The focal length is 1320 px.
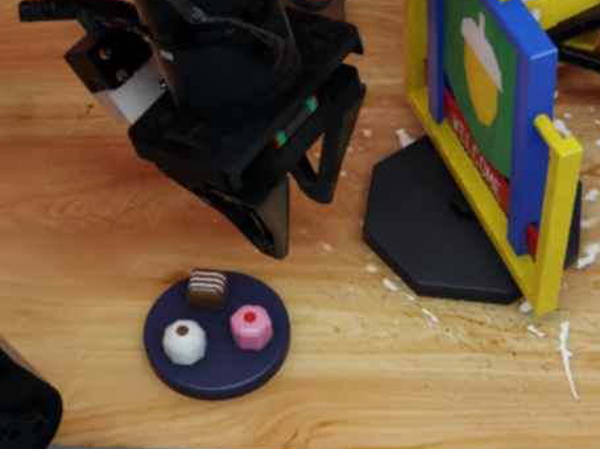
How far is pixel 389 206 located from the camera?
0.795 m

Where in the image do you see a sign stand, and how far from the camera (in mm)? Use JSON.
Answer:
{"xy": [447, 220], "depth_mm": 786}

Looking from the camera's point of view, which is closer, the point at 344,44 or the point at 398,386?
the point at 344,44

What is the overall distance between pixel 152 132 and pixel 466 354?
9.66 inches

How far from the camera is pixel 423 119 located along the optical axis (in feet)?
2.671

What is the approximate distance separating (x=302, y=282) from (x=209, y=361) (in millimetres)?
81

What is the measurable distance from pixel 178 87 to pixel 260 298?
21.1 centimetres

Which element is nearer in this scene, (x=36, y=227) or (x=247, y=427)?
(x=247, y=427)

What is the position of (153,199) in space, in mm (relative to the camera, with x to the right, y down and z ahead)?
(-92, -16, 827)

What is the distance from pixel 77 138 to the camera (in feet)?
2.835

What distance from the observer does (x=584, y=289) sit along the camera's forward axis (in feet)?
2.521

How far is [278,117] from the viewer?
0.580 m

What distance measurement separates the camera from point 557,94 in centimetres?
86.7

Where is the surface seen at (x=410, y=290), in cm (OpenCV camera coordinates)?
(6.4, 3.8, 77.3)

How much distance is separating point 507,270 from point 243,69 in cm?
26.0

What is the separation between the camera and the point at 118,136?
864mm

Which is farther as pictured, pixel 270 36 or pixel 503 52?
pixel 503 52

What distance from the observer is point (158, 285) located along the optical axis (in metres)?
0.784
